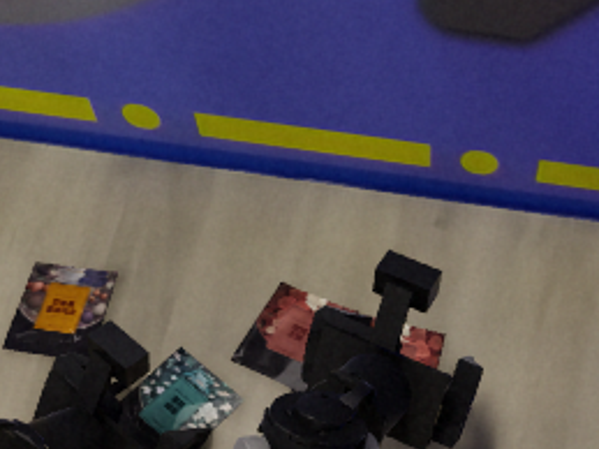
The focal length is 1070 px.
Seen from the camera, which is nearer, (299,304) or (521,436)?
(521,436)

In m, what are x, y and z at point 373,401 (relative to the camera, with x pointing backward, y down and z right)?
(-0.713, 0.119, 0.049)

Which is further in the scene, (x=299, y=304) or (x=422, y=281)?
(x=299, y=304)

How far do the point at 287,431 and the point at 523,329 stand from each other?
0.373 metres

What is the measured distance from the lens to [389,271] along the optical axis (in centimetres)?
74.6

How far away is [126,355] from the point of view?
0.803m

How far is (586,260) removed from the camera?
3.232 ft

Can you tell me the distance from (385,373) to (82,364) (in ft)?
0.877

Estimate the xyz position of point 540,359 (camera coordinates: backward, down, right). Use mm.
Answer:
(-933, 120, 214)

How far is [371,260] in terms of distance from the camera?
3.295 feet

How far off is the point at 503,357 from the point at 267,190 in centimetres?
28.4

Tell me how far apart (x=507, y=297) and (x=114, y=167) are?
15.86 inches

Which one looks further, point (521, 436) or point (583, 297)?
point (583, 297)

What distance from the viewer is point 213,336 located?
0.974 m

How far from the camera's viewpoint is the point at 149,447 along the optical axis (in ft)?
3.018

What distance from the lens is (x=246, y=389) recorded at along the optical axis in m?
0.943

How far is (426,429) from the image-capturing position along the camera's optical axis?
2.542 feet
